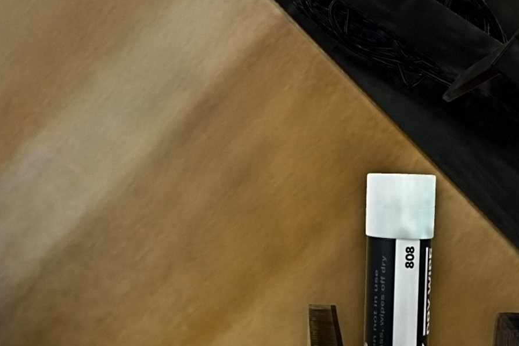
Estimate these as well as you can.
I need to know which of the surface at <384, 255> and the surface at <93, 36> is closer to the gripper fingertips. the surface at <384, 255>
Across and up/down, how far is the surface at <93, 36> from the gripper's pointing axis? 8.9 cm to the left and 7.6 cm up
